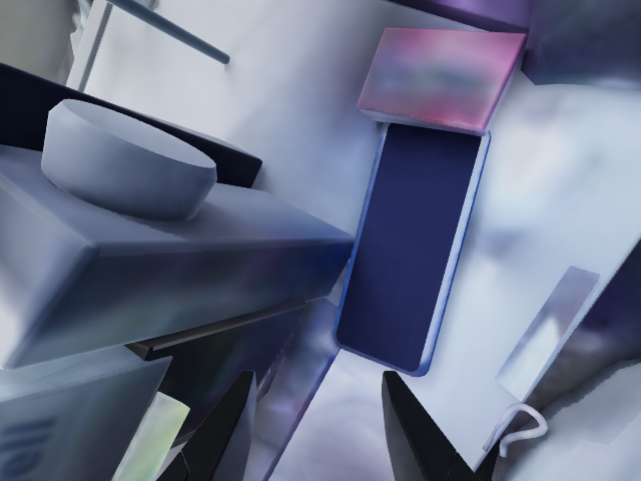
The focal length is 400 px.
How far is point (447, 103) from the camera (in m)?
0.245
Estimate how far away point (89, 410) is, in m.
0.160
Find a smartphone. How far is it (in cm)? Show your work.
Position in the image: (416, 214)
Edges: (379, 363), (437, 129)
Size in the image = √((437 − 379)² + (363 − 129)²) = 241 px
True size ≈ 16.9 cm
Distance = focal length × true size ÷ size in the image = 400 × 16.9 ÷ 241 = 28.0 cm
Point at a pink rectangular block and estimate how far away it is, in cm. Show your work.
Position in the image: (454, 88)
Edges: (370, 65), (510, 86)
Size in the image = √((510 − 370)² + (86 − 65)²) = 142 px
True size ≈ 8.8 cm
Distance = focal length × true size ÷ size in the image = 400 × 8.8 ÷ 142 = 24.8 cm
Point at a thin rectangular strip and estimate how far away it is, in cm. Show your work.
Position in the image: (557, 324)
Edges: (507, 389), (583, 269)
Size in the image = √((583 − 507)² + (389 − 269)²) = 142 px
True size ≈ 8.8 cm
Distance = focal length × true size ÷ size in the image = 400 × 8.8 ÷ 142 = 24.8 cm
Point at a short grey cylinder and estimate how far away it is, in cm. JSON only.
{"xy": [170, 172], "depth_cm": 15.6}
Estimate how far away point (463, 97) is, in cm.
24.2
